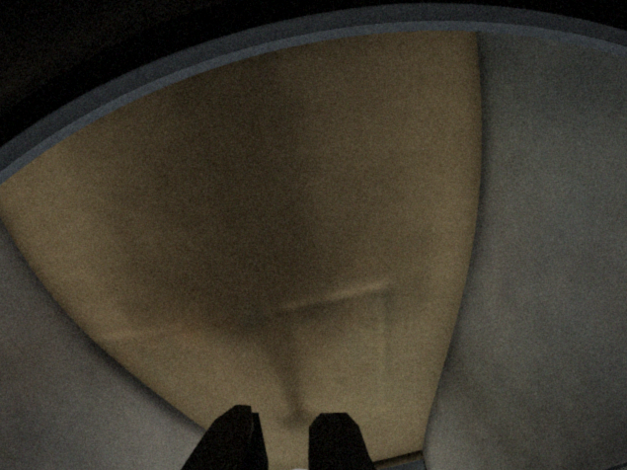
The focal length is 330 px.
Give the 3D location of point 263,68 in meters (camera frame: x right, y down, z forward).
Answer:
(-0.011, -0.036, 0.065)

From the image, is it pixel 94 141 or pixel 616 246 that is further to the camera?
pixel 94 141

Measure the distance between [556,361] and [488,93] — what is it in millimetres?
66

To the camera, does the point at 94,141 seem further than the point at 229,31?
No

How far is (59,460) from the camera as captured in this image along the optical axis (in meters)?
0.067

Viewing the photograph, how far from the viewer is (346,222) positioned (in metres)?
0.088

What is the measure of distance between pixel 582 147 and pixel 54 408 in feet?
0.503

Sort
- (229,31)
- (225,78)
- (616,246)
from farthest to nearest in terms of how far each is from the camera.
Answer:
(229,31), (225,78), (616,246)

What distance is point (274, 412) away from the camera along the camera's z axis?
0.538ft

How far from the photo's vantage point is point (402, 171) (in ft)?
0.266

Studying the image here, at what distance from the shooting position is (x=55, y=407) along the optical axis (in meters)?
0.076

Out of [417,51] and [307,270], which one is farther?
[307,270]

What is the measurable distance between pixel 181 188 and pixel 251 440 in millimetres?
65

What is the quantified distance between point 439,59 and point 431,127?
0.017 meters

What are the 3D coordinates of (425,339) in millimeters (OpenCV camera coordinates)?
(48, 44, 132)

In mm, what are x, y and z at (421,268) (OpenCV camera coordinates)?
(34, 10, 102)

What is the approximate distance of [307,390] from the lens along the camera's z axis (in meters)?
0.149

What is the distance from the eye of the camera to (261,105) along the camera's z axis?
0.069m

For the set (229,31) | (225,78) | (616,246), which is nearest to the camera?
(616,246)

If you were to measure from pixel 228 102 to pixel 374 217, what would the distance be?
47mm

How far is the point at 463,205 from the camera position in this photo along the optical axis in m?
0.089

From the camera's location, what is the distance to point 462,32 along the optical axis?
63mm

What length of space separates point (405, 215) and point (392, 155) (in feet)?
0.060
